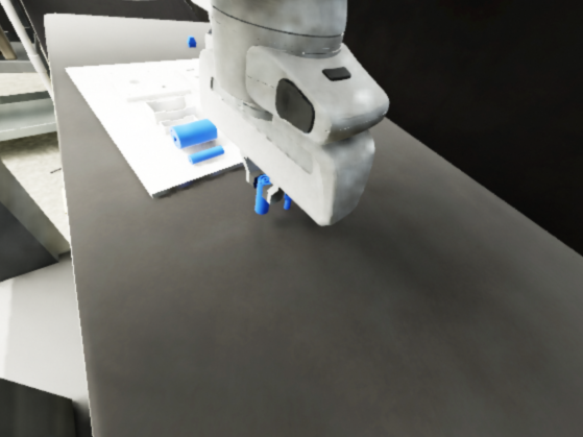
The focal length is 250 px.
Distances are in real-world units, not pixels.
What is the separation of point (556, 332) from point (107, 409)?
1.465 ft

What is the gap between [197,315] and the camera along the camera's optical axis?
0.251 metres

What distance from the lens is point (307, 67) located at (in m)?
0.136

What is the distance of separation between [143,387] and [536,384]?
1.172 ft

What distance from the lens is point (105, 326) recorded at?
0.238 m

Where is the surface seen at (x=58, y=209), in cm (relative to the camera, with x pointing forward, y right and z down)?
(122.7, -102.3, -5.8)

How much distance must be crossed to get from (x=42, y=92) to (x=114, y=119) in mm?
1618

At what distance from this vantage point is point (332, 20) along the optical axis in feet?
0.434

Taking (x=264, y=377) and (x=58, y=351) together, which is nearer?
(x=264, y=377)

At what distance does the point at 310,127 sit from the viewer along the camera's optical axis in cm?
13.8

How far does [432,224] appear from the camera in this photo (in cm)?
36.6

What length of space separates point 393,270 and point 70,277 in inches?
33.41

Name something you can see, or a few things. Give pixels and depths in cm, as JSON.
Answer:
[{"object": "thick blue cylinder", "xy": [178, 134], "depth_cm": 35.6}]

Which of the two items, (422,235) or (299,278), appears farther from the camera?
(422,235)

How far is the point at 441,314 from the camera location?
0.920 feet

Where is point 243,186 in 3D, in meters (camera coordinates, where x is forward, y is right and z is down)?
(0.362, -0.065, -0.050)

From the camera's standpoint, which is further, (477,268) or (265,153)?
(477,268)

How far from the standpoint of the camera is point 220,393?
0.219 m
